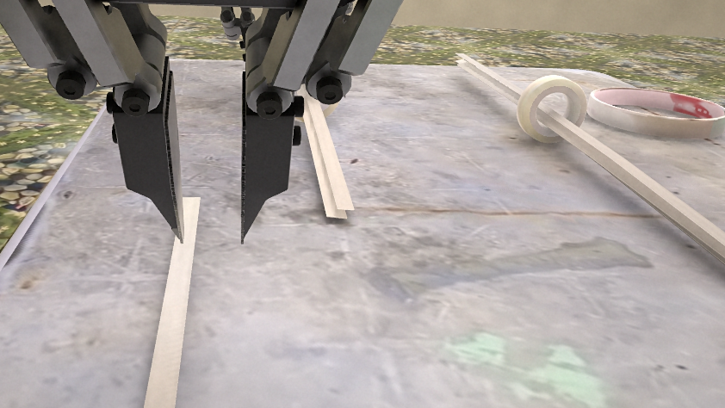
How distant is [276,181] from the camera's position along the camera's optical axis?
0.169 m

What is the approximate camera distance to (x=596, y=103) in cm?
49.2

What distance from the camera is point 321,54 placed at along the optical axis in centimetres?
14.2

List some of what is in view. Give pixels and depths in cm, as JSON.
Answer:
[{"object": "white tape roll", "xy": [557, 84], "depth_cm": 41.8}, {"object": "thin white ring", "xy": [665, 99], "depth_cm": 53.4}, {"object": "white strip", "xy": [170, 355], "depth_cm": 19.6}]

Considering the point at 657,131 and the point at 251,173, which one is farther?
the point at 657,131

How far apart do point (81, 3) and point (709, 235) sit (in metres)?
0.267

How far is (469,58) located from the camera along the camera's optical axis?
1.877ft

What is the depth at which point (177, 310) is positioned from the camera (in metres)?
0.218

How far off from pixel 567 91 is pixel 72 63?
1.126 ft

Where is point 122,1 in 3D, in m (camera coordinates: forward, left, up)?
(0.122, 0.044, 0.037)

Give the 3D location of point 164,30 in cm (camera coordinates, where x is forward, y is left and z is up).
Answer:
(15.2, 4.6, 4.0)

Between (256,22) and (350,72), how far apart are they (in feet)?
0.113

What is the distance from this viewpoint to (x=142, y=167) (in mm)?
159

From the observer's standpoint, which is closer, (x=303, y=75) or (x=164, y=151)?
(x=303, y=75)

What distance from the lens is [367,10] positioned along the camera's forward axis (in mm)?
123

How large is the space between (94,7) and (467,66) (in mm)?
472

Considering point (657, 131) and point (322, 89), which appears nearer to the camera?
point (322, 89)

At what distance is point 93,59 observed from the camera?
0.123m
